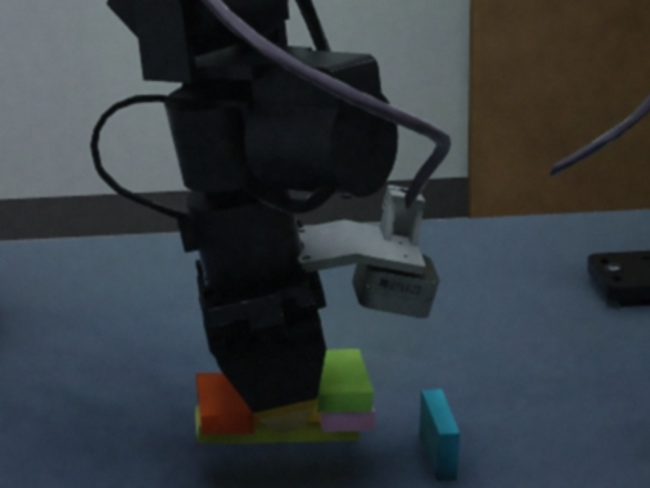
The difference in camera distance, the point at <575, 242> minus the point at <219, 86>, is 45 cm.
The difference in camera distance, the point at <51, 257> minus the point at <103, 433>, is 29 cm.
The difference in camera distance, the point at <562, 340> minus the point at <438, 452>, is 20 cm.
The camera depth at the pink block at pixel <341, 418> is 116 cm.
The Euclidean distance from the teal block at pixel <439, 442> to the pink block at pixel <341, 418> measures 6 cm.
The camera depth at the teal block at pixel <439, 442> is 117 cm.
Measured from the camera, the point at <641, 361> is 134 cm away.
